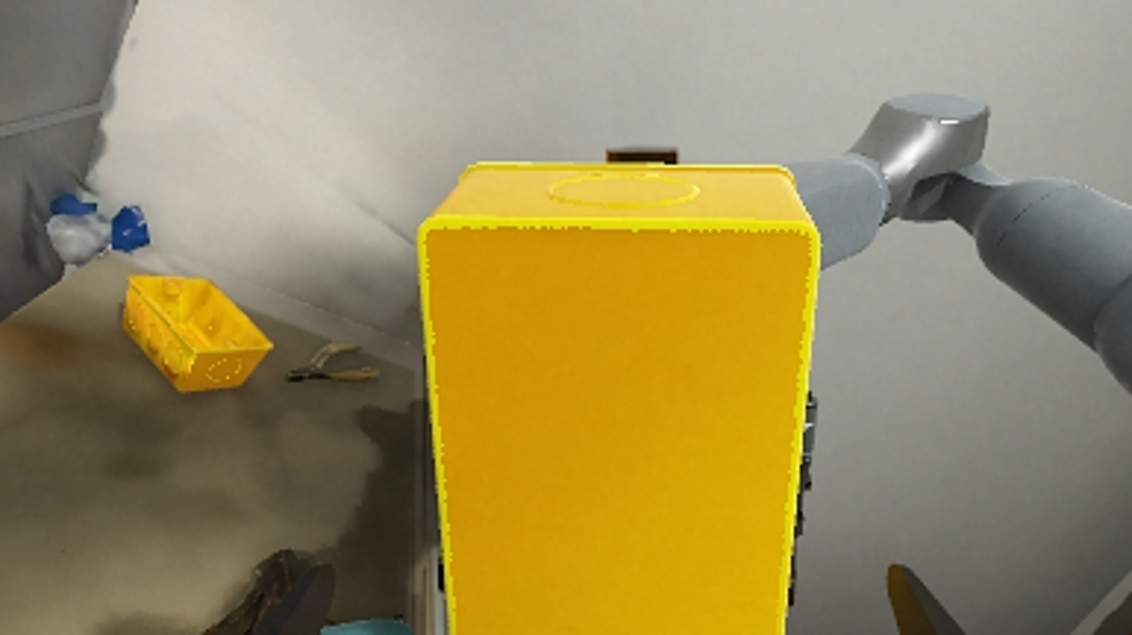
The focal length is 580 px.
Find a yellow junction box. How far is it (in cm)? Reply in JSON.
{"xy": [601, 313], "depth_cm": 8.3}
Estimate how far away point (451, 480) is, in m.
0.091
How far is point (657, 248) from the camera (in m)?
0.081
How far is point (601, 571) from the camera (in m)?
0.095
